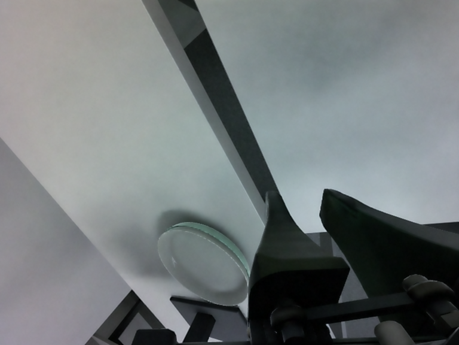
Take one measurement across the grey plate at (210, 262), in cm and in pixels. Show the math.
Real span ≈ 18.6 cm
Edges: (162, 234), (246, 297)
Span in pixels = √((246 - 162)² + (297 - 234)²) = 105 px
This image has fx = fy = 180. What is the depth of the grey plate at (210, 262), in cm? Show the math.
Depth = focal length · real span / span in pixels = 180 · 18.6 / 105 = 31.9 cm
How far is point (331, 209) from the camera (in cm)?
10.4
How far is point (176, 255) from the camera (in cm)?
35.8
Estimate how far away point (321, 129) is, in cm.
17.1
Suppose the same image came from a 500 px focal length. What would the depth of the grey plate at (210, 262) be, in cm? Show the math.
Depth = focal length · real span / span in pixels = 500 · 18.6 / 105 = 88.6 cm
